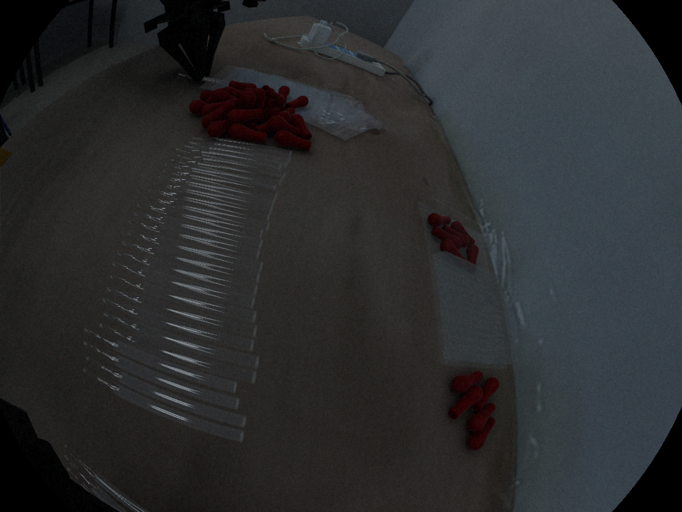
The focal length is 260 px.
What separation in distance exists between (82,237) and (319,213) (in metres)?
0.19

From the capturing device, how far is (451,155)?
1.461 feet

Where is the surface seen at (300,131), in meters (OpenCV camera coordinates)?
(-0.043, -0.133, 0.251)

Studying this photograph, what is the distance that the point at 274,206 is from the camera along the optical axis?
19.4cm

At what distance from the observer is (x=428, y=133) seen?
1.488 feet

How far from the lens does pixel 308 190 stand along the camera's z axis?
0.719 feet

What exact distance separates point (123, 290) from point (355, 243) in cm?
17.4

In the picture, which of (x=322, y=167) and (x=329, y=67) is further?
(x=329, y=67)

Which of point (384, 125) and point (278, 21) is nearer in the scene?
point (384, 125)

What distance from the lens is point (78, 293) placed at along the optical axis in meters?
0.10

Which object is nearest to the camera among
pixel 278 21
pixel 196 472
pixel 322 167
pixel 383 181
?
pixel 196 472

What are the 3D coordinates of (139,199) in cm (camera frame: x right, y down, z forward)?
(-14.7, -4.1, 14.4)

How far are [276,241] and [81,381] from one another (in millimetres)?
161

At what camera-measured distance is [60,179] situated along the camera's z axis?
11.2 centimetres

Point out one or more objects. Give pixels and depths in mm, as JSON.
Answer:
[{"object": "glass tube", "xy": [234, 341], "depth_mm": 125}, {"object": "small clear bag", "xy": [459, 297], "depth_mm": 204}]

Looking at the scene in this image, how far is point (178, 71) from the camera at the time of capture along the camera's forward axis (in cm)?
24.2

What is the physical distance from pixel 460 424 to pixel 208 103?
38.2 centimetres

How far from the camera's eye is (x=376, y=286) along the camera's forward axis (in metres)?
0.20
